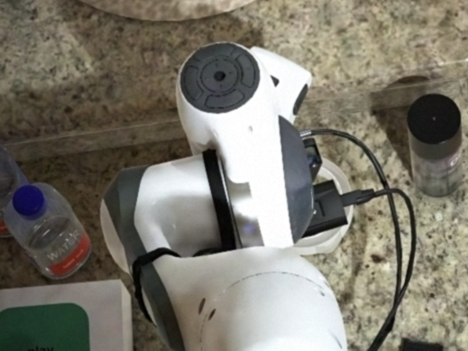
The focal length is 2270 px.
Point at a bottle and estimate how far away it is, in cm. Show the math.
Position in the image: (426, 171)
Edge pixels: (412, 171), (462, 167)
Size in the image = sqrt((462 - 412)**2 + (171 - 167)**2) = 50 px
Physical size ~ 5.0 cm
Distance from the camera = focal length * physical size / size in the image = 2270 * 5.0 / 50 = 227.0 cm
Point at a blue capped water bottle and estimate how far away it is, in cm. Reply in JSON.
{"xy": [57, 256], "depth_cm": 223.9}
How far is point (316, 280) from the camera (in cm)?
172.1
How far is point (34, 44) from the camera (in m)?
2.270
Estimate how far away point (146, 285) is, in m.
1.800
